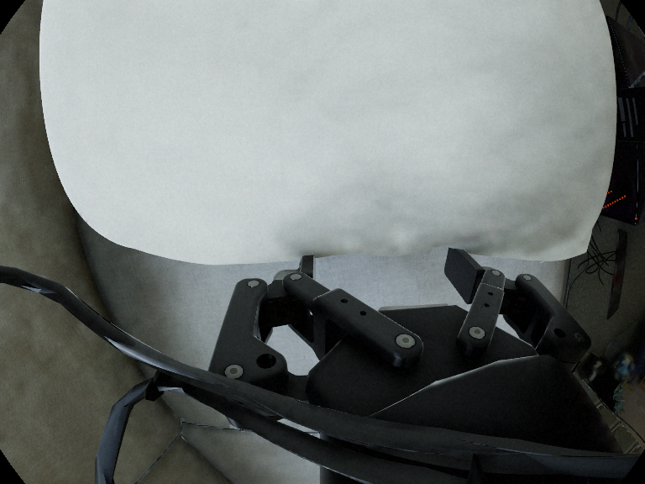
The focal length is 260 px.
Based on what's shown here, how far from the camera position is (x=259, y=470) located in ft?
1.212

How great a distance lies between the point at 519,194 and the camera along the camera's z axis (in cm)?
9.8

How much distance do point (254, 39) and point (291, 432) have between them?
10.5 cm

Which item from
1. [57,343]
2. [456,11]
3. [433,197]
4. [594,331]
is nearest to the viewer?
[456,11]

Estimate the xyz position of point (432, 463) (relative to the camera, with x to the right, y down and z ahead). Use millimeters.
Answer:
(13, 26, 22)

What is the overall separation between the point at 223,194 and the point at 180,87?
48mm

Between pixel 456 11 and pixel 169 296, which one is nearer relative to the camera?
pixel 456 11

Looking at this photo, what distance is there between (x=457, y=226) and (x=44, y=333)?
38.1 centimetres

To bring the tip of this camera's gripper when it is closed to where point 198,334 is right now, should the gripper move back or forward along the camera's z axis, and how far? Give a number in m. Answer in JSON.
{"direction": "forward", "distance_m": 0.086}

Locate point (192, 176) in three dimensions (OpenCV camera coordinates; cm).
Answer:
(-5.4, -2.7, 9.8)

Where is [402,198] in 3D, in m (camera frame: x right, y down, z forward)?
(0.032, -0.017, 0.102)

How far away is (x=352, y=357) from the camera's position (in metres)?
0.075

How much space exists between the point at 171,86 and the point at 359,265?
19.2 cm

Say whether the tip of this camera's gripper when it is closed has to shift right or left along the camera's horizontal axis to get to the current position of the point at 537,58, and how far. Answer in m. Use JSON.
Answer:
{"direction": "right", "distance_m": 0.047}

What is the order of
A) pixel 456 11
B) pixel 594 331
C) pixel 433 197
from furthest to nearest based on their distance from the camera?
pixel 594 331
pixel 433 197
pixel 456 11

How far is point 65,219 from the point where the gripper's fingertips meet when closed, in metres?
0.346

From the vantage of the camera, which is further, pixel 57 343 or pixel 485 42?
pixel 57 343

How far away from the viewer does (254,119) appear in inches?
3.32

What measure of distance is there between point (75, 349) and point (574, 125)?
18.00 inches

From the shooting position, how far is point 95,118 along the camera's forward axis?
0.246 feet

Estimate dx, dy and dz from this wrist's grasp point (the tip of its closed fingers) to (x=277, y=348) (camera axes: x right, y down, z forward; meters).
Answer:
(-0.085, 0.106, 0.086)

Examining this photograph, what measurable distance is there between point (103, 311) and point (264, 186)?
12.71 inches

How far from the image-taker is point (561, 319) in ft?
0.244

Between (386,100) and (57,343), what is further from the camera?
(57,343)

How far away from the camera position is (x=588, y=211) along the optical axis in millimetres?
99

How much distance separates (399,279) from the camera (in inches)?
9.07

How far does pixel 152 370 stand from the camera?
29.0 cm
